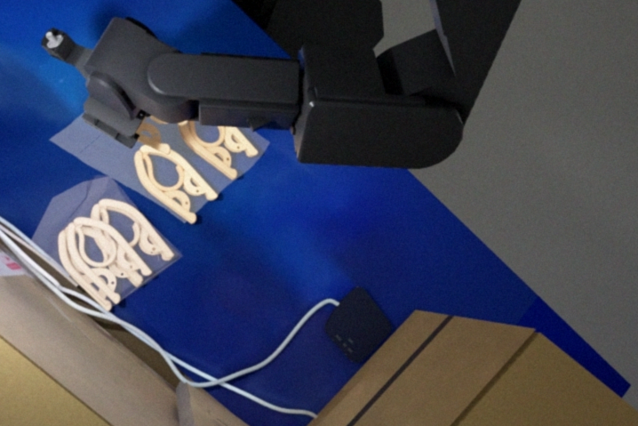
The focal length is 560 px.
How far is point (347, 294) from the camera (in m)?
0.888
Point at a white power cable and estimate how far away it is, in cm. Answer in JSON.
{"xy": [125, 324], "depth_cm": 81.5}
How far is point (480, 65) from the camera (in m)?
0.531
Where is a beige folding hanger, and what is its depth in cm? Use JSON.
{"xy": [181, 163], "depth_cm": 82.8}
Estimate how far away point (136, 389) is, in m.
0.669
